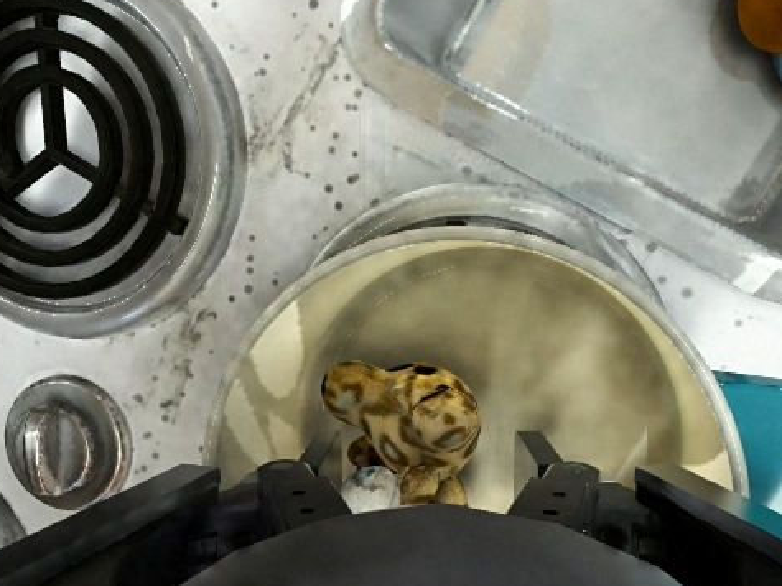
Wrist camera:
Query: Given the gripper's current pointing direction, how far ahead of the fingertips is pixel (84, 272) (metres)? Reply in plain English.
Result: Ignoring sideways offset, pixel (84, 272) is ahead of the fingertips along the gripper's axis by 0.053 m.
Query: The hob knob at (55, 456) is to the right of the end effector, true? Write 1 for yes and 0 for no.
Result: 0
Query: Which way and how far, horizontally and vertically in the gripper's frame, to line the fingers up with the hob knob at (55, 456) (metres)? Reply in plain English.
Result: The sideways and vertical offset from the gripper's axis to the hob knob at (55, 456) is 0.138 m left and 0.012 m down.
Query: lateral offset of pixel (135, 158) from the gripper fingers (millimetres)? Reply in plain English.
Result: To be in line with pixel (135, 158), the fingertips should slide 96 mm left.
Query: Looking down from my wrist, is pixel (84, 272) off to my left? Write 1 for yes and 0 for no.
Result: 1
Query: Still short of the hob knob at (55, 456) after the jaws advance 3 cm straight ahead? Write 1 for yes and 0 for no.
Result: 1
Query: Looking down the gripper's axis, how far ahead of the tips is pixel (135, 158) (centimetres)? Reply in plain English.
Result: To be level with pixel (135, 158), the gripper must still advance 3.4 cm.
